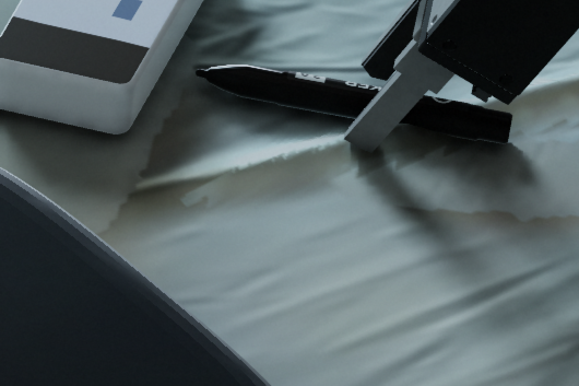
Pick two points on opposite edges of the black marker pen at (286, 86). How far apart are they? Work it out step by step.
Actual size ≈ 1.5 cm
Edge pixels: (283, 106), (289, 71)
Apparent size = sqrt((289 - 283)^2 + (106 - 71)^2) = 36 px
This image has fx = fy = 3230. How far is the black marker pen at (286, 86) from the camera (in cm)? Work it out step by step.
Distance from the camera = focal length * actual size / apparent size = 3230 * 1.5 / 36 = 134.6 cm
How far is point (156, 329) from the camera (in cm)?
110.7
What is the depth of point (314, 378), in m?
1.25
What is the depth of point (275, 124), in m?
1.36
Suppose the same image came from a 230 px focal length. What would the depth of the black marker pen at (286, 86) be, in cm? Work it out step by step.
Distance from the camera = focal length * actual size / apparent size = 230 * 1.5 / 36 = 9.6 cm
